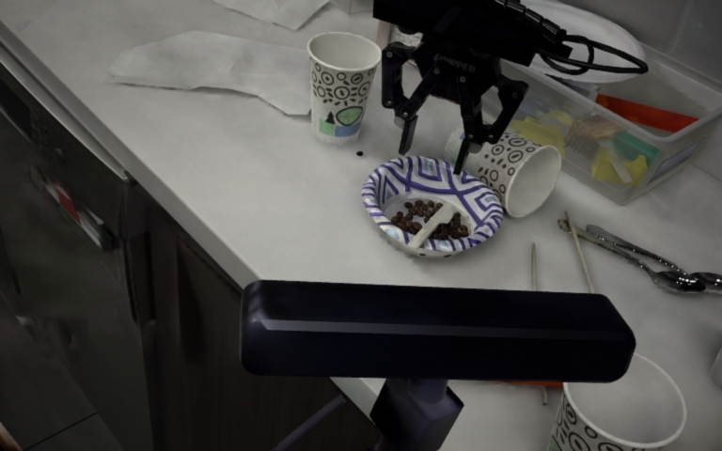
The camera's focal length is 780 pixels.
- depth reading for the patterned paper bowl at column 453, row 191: 88.3 centimeters
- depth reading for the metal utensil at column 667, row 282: 83.8 centimeters
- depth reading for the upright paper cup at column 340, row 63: 96.0 centimeters
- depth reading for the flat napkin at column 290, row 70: 107.3 centimeters
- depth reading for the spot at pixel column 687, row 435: 68.7 centimeters
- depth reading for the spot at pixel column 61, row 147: 104.2 centimeters
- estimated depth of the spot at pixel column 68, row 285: 135.1 centimeters
